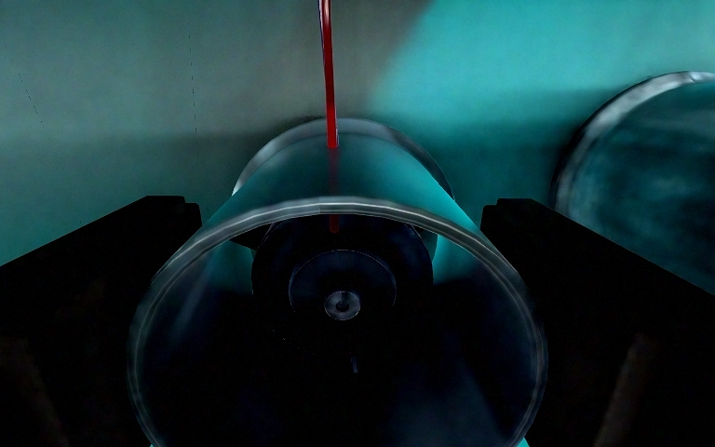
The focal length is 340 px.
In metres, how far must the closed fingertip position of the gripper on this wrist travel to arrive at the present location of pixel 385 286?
0.009

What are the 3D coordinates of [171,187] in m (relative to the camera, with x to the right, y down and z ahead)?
(-0.051, -0.010, 0.095)

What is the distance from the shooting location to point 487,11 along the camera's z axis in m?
0.08

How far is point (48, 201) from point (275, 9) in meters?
0.08

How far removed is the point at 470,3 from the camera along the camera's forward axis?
8.1 cm

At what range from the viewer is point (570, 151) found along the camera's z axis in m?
0.09

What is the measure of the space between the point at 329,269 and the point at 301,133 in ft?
0.11

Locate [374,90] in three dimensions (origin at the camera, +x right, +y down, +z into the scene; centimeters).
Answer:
(0.4, -3.4, 8.7)

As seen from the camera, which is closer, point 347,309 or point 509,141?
point 347,309

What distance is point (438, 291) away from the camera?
3.24 inches

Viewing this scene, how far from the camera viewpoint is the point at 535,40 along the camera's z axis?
0.276ft

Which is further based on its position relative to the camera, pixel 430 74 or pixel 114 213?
pixel 430 74

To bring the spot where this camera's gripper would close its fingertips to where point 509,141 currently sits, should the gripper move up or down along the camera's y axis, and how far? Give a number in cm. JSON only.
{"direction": "up", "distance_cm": 3.1}

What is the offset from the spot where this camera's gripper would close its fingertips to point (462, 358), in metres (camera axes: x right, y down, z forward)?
(0.022, 0.016, -0.004)

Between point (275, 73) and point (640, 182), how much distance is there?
0.281 ft

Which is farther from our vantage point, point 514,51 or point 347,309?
point 514,51

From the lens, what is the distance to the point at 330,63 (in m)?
0.06

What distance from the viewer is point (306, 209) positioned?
3.4cm

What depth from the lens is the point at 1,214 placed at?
0.315 feet

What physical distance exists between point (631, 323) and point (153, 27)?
0.10 meters

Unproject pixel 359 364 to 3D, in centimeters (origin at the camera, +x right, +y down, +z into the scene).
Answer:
(0.1, 3.3, 8.0)

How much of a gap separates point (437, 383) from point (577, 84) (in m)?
0.08

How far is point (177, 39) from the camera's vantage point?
0.08 m

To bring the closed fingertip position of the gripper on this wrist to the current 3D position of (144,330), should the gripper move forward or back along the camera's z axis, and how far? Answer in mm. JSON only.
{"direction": "back", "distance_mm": 29}

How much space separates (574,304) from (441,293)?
0.139 ft
